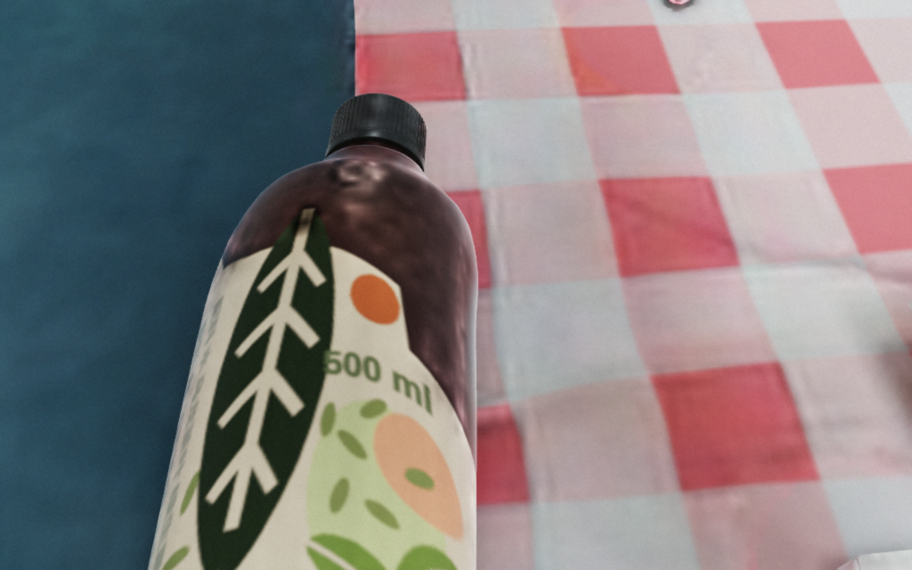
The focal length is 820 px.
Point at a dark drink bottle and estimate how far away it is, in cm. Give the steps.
Location: (312, 301)
Endpoints: (193, 355), (476, 357)
Apparent size = sqrt((476 - 193)^2 + (357 - 355)^2) = 283 px
Actual size: about 6.3 cm
Depth = focal length * actual size / apparent size = 820 * 6.3 / 283 = 18.3 cm
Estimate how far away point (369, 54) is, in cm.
31.6
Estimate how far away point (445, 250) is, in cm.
19.6
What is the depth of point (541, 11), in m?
0.34
